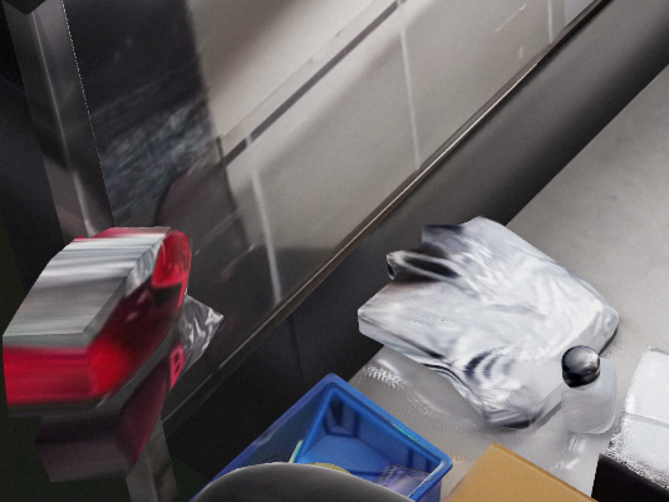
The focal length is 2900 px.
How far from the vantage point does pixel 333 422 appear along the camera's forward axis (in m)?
3.064

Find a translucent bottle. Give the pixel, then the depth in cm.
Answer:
[583,404], 298.9 cm

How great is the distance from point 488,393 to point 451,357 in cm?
6.1

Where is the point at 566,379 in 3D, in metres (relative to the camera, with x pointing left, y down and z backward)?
(-0.239, 0.133, -2.985)

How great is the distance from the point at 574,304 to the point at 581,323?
24mm

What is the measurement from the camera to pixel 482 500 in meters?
2.937

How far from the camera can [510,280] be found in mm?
3101

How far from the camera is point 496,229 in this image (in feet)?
10.369

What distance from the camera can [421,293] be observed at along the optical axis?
310.0 cm

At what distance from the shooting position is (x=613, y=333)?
309.9cm

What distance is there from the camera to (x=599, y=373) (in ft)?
9.788

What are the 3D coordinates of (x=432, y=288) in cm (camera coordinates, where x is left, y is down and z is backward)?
(-10.5, 4.0, -310.1)

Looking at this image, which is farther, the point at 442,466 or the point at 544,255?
the point at 544,255

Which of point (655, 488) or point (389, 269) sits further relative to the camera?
point (389, 269)

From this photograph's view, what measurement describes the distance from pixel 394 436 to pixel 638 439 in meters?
0.251

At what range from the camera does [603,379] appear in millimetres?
2993

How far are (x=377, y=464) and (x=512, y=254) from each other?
0.283m
